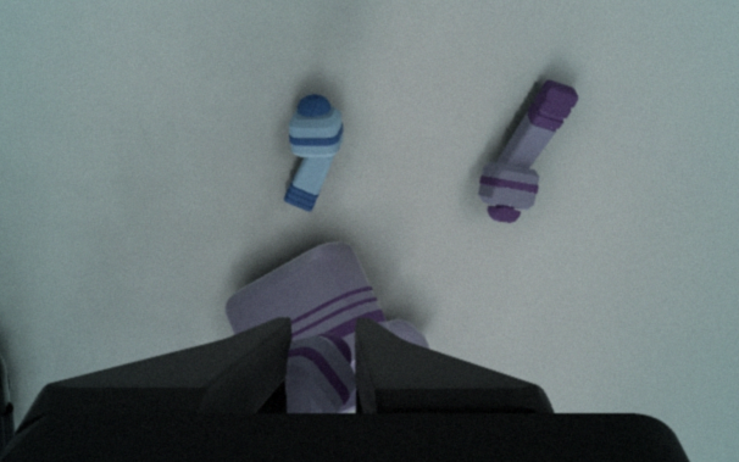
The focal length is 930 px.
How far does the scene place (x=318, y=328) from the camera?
270 millimetres

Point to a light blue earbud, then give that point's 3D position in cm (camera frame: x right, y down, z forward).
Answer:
(317,146), at (-1.4, -2.3, 24.9)

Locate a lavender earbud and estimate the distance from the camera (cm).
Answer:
(514, 171), 24.5 cm

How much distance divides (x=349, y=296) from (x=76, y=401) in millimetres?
170

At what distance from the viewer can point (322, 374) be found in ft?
0.548

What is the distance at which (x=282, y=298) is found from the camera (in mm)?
276

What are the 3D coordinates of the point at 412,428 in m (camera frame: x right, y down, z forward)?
(0.004, 0.020, 0.096)

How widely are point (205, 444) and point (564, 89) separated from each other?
16.7cm

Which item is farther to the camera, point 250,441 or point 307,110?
point 307,110

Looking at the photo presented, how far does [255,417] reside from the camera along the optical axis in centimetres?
9.7

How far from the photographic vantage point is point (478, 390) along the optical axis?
0.332 feet

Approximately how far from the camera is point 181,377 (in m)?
0.109

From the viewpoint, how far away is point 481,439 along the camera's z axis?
95 millimetres

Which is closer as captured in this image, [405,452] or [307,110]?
[405,452]

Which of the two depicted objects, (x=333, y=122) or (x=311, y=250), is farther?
(x=311, y=250)

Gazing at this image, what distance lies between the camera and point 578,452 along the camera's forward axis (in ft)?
0.302

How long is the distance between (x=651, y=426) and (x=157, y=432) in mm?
51

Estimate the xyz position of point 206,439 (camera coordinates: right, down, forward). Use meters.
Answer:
(-0.017, 0.021, 0.095)

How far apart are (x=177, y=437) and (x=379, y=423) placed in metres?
0.021
